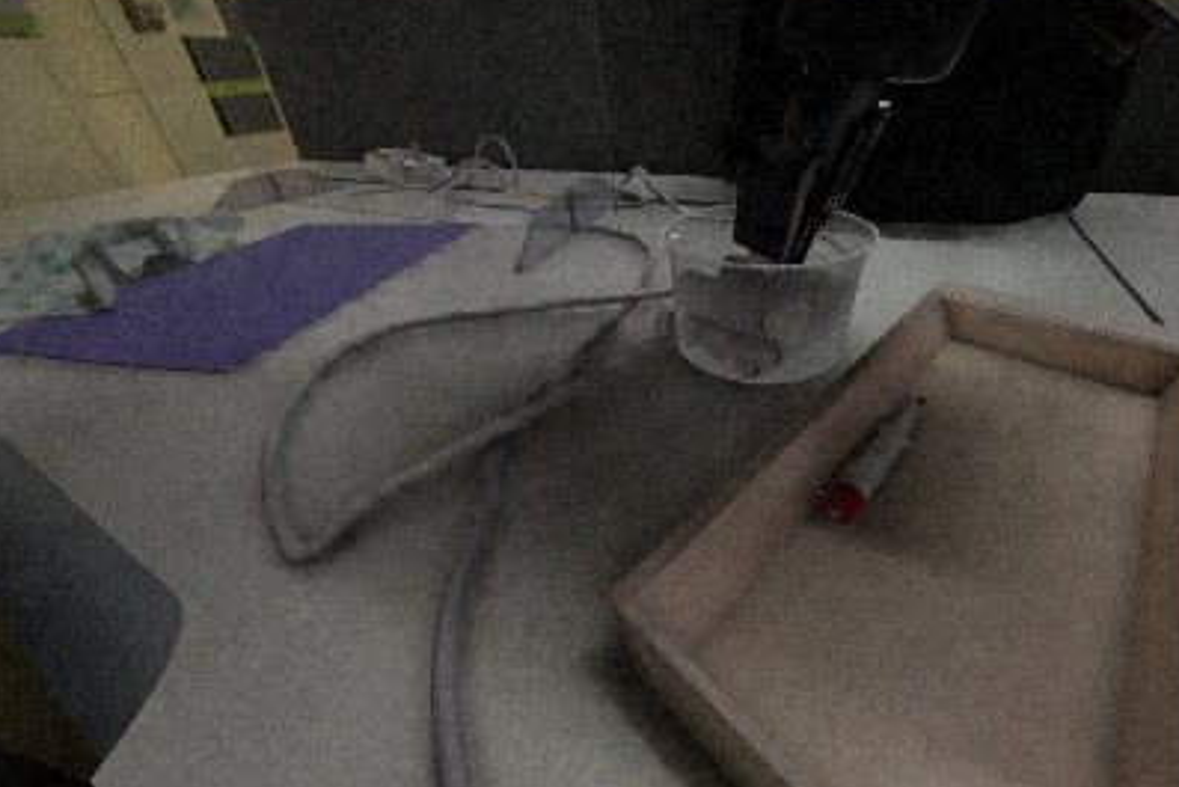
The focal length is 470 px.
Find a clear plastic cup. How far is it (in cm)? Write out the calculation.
Location: (726, 304)
Endpoints: (671, 290), (854, 300)
Size in pixels = sqrt((854 - 671)^2 + (300 - 290)^2) = 183 px
Physical size ≈ 9.5 cm
Depth = focal length * physical size / size in pixels = 470 * 9.5 / 183 = 24.4 cm
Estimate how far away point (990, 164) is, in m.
0.429
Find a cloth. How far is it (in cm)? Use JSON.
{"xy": [49, 274], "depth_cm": 48.6}
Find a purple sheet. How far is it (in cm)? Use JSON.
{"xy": [239, 325], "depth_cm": 35.8}
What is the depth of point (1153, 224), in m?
0.441
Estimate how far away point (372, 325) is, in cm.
35.1
